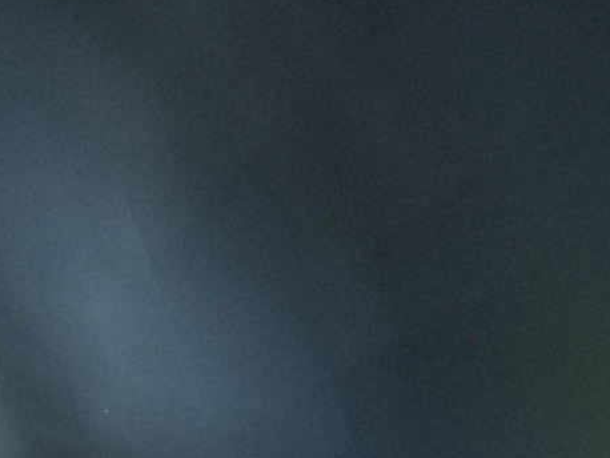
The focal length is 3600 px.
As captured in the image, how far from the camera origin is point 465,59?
2.568 feet

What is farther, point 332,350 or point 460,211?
point 332,350

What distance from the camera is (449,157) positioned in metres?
0.81

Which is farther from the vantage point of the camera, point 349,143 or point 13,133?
point 13,133

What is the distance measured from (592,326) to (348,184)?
86 mm

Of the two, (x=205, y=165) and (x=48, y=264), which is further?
(x=48, y=264)

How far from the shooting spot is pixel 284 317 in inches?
35.61

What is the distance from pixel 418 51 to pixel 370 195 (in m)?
0.06

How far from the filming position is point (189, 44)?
882mm

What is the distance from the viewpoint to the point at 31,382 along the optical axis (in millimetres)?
1052

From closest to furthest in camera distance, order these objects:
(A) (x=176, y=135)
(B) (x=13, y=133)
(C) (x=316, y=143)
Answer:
(C) (x=316, y=143)
(A) (x=176, y=135)
(B) (x=13, y=133)

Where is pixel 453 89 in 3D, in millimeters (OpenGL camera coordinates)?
(33, 31, -792)

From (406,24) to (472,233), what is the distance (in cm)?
5.1

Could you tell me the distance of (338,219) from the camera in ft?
2.82

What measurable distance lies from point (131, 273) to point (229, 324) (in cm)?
4.6

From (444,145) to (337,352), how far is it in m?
0.10

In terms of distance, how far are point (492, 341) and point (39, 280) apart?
0.22 metres

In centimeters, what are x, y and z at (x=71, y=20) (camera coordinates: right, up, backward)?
(-6.0, 5.4, -92.8)

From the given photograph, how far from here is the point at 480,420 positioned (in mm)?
847

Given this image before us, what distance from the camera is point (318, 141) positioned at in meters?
0.85

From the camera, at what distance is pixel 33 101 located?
0.97 meters

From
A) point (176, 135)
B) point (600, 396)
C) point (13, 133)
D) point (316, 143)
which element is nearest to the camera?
point (600, 396)

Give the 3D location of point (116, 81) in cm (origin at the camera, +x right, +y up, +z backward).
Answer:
(-4.8, 3.8, -92.3)
